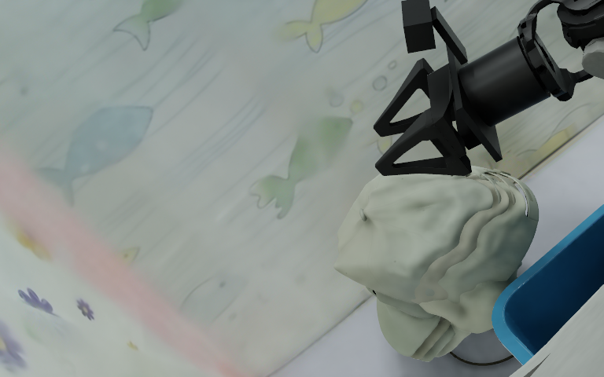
Prompt: How far away does the pale cap seen at (417, 228) sit from the point where this was shot?
(1) 75.3cm
(2) 113.3cm
Response: (1)

Prompt: The point at (510, 244) — depth?
(1) 75.1cm
(2) 37.9cm
Response: (1)

Prompt: Depth to the point at (412, 24), please.
(1) 54.1cm
(2) 78.0cm
Response: (1)

Prompt: How far back from the lens is the point at (543, 214)?
(1) 211.8cm
(2) 100.4cm
Response: (2)

